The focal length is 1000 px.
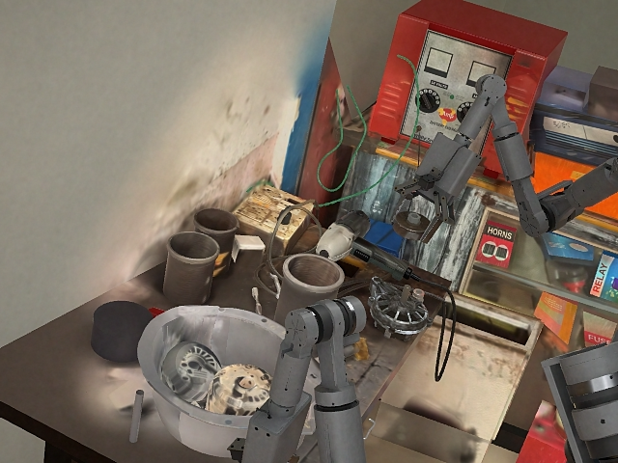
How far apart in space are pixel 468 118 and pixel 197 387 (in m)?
0.734

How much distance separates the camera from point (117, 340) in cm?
186.6

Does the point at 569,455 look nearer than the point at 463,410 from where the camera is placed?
Yes

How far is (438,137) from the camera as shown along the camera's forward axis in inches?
77.25

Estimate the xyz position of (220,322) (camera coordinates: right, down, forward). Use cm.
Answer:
(-15.9, 16.4, 179.2)

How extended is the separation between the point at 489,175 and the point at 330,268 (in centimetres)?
82.5

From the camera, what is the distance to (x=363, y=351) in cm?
206.1

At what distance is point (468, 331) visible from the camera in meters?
2.675

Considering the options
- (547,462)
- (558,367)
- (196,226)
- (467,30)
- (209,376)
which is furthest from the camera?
(547,462)

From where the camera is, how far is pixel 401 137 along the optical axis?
264.3cm

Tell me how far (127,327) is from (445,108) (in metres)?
1.089

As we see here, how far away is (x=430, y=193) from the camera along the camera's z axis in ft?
6.439

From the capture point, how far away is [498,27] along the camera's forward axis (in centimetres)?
254.8

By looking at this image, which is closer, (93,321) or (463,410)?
(93,321)

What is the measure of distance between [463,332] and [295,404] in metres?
1.517

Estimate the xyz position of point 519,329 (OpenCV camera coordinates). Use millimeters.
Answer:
(592, 275, 2799)

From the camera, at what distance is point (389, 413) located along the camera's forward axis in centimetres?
290.5
